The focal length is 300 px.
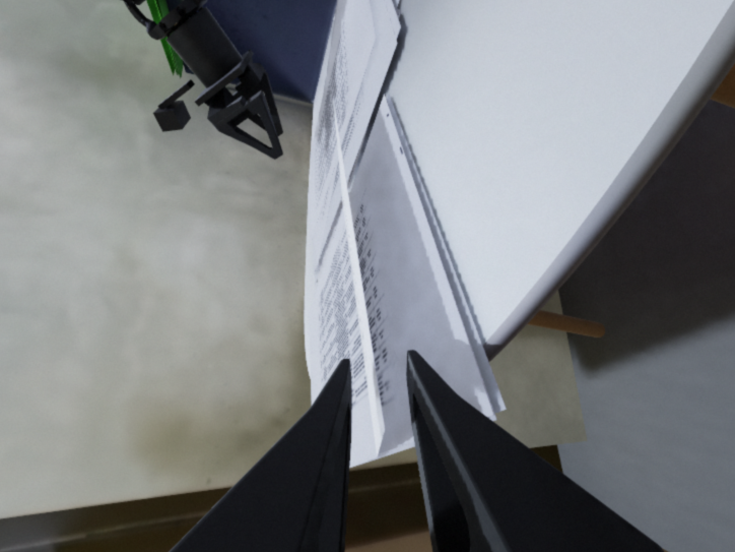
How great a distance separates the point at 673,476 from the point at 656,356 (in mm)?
233

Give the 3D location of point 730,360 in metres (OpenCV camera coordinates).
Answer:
(0.656, 0.151, 0.557)

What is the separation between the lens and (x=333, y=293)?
0.318 meters

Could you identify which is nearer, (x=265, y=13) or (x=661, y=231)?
(x=265, y=13)

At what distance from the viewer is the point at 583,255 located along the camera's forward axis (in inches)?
3.42

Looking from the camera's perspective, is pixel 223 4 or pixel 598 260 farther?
pixel 598 260

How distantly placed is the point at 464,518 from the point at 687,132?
91.3 centimetres

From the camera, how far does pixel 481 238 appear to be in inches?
4.70

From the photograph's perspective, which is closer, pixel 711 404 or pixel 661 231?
pixel 711 404

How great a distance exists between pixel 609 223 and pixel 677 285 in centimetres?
79.6

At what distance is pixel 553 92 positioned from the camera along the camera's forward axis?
9.2 centimetres

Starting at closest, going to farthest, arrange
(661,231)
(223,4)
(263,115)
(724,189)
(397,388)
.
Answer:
(397,388), (263,115), (223,4), (724,189), (661,231)

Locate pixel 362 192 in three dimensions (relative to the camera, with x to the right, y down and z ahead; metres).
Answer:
(-0.004, -0.070, 0.250)

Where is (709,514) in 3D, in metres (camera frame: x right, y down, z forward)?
(0.630, 0.438, 0.574)

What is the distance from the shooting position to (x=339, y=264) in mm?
301

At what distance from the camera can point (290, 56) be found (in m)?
0.558

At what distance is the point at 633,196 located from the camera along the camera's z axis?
0.077 metres

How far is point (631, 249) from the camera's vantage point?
27.95 inches

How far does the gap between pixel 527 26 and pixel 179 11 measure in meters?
0.357

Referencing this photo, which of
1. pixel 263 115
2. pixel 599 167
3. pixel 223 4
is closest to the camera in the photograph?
pixel 599 167

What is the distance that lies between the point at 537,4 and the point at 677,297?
797mm

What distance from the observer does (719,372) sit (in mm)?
569

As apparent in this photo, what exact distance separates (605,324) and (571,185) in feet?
2.845
